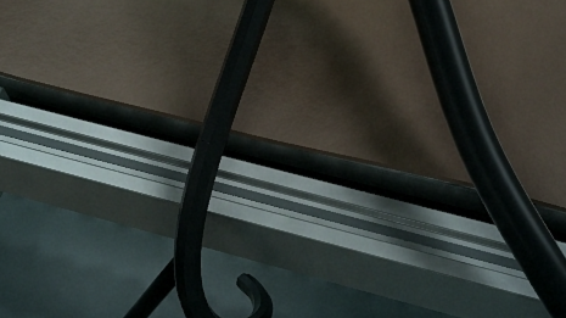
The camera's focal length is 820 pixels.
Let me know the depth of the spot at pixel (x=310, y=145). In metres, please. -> 0.198 m
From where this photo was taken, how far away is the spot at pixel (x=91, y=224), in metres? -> 1.005 m
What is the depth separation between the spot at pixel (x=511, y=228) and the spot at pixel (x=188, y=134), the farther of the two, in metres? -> 0.039 m
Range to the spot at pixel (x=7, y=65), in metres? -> 0.210 m
